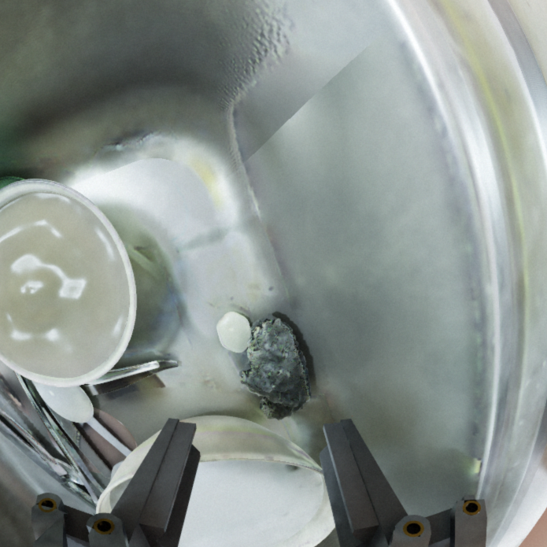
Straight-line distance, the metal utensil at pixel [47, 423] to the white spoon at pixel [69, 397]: 0.045 meters.
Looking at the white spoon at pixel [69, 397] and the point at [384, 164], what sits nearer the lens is the point at [384, 164].
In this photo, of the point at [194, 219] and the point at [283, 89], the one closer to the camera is the point at [283, 89].
